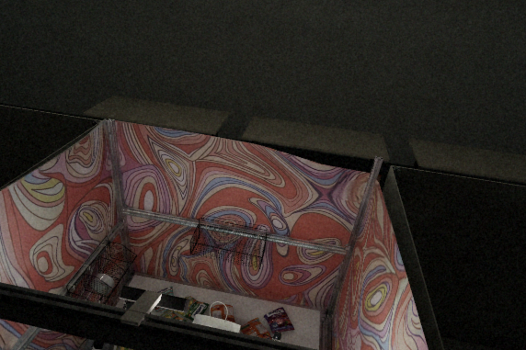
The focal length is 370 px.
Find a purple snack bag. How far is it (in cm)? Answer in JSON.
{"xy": [276, 320], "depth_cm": 194.7}
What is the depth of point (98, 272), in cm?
181.1
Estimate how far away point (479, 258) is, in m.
1.706
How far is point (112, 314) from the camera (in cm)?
77.8
